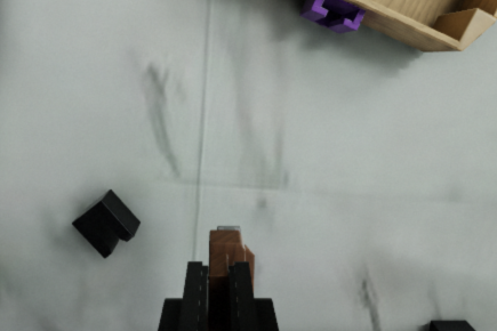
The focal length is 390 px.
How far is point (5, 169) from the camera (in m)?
0.237
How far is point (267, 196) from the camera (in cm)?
24.1
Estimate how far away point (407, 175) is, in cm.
23.7
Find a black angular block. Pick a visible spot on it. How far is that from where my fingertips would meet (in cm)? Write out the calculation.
Where the fingertips would meet: at (218, 297), depth ≈ 14.0 cm
Black angular block: at (95, 225), depth ≈ 22.3 cm
Ahead = object depth − fingertip depth = 22.3 − 14.0 = 8.3 cm
Right of the fingertips ≈ -7.1 cm
Down from the fingertips ≈ -0.9 cm
Distance = √(ahead² + right² + down²) = √(8.3² + (-7.1)² + (-0.9)²) = 11.0 cm
